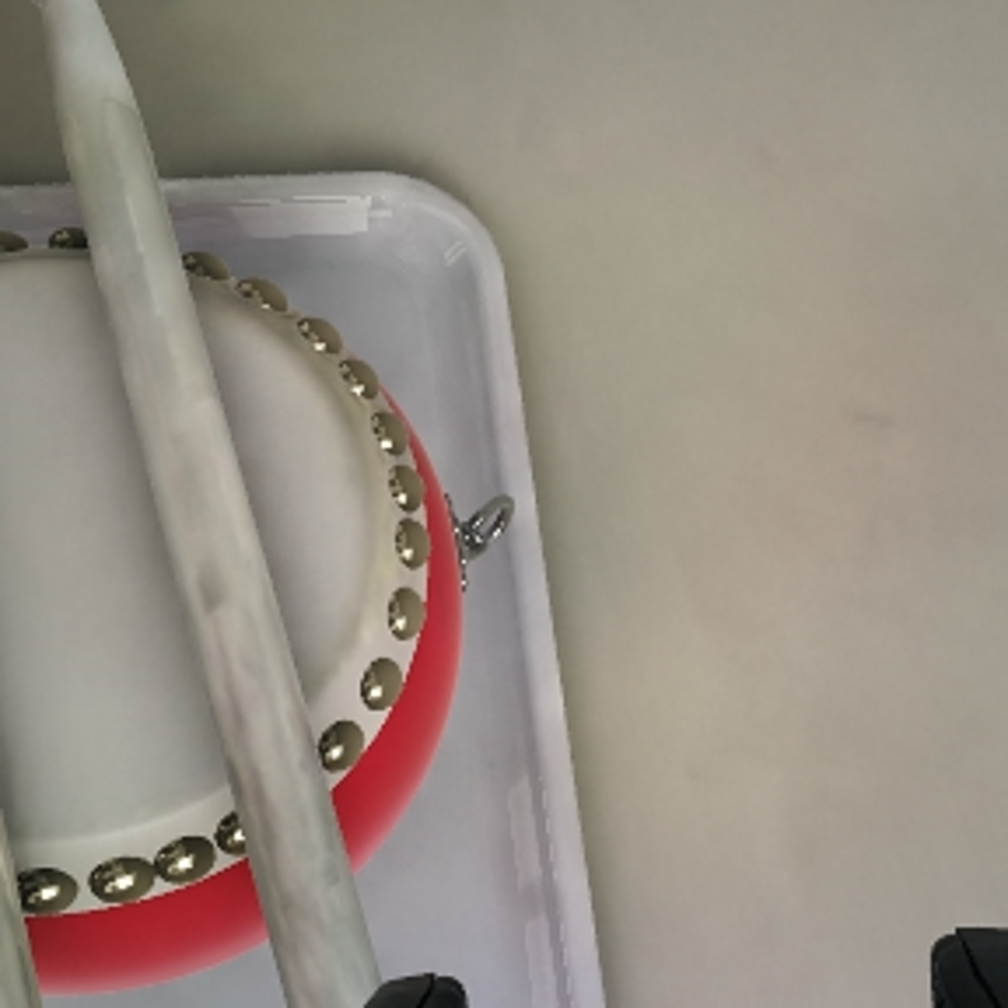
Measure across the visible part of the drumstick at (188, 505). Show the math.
Real size ≈ 1.4 cm
Endpoints: (157, 514), (244, 491)
Apparent size = √((244 − 157)² + (514 − 491)²) = 90 px
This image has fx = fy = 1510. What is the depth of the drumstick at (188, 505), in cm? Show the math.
Distance = focal length × real size ÷ apparent size = 1510 × 1.4 ÷ 90 = 23.5 cm
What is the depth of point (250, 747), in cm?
23.1
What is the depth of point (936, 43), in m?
0.46
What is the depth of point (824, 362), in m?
0.42
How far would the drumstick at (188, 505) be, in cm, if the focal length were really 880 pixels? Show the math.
Distance = focal length × real size ÷ apparent size = 880 × 1.4 ÷ 90 = 13.7 cm
